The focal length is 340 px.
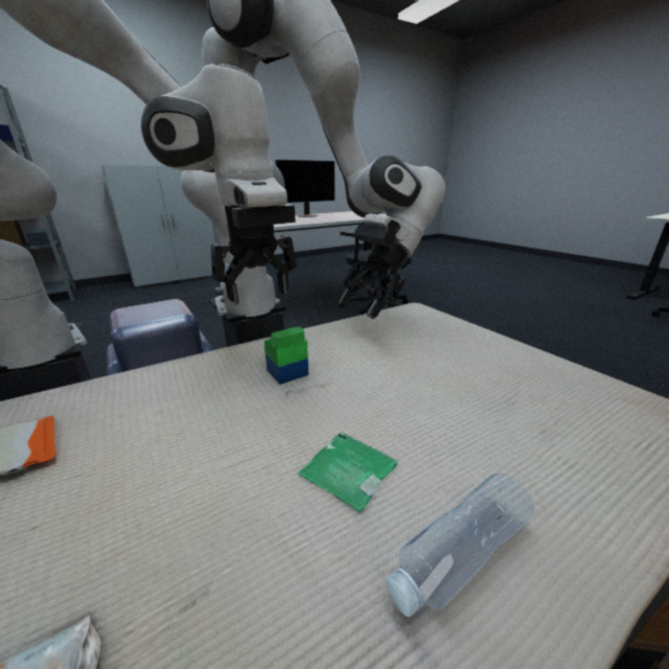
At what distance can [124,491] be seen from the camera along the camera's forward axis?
41.9cm

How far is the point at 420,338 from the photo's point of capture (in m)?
0.813

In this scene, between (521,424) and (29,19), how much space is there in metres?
0.878

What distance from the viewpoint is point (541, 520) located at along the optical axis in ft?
1.247

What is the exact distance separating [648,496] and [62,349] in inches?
41.11

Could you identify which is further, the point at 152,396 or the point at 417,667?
the point at 152,396

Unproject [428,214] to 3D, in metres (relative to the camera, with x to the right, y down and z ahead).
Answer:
(0.196, -0.251, 0.704)

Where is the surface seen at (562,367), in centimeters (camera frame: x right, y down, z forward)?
(46.4, 6.7, 68.3)

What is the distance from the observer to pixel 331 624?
0.293m

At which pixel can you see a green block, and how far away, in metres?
(289, 345), 0.615 metres

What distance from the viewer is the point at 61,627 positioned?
0.292 metres

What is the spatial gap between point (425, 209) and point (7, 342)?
887 millimetres

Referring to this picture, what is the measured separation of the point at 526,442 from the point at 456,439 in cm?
10.0

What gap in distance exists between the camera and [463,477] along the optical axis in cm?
43.5

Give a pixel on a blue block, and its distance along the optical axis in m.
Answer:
[283,375], 0.631 m

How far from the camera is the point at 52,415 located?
555 millimetres

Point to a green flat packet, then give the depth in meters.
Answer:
(355, 467), 0.444 meters

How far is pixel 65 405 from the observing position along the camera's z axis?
0.581 metres

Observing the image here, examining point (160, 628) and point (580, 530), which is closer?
point (160, 628)

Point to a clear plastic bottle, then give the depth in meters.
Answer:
(450, 555), 0.296 meters

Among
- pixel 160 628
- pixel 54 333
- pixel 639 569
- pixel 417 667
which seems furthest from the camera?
pixel 54 333
